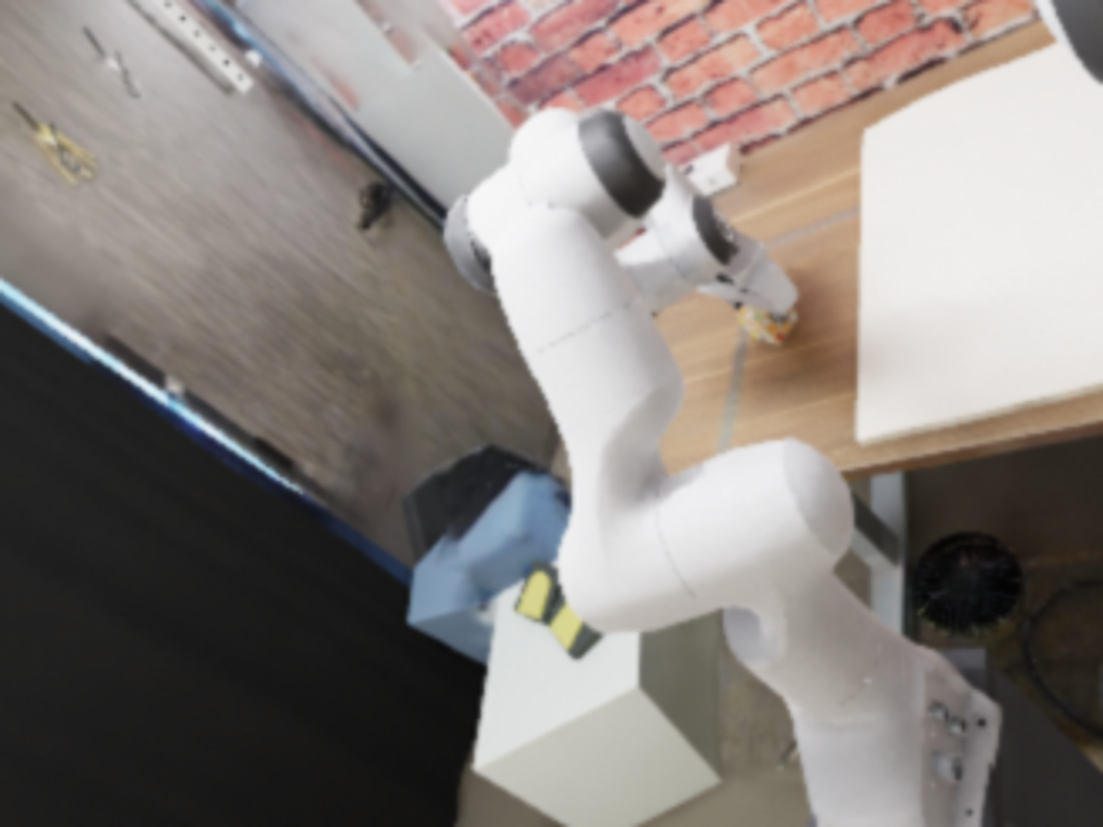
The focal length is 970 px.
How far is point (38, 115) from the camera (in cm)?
233.9
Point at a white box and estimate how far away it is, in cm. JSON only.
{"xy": [569, 754], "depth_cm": 192.3}
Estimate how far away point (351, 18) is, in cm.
270.3
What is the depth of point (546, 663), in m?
2.00
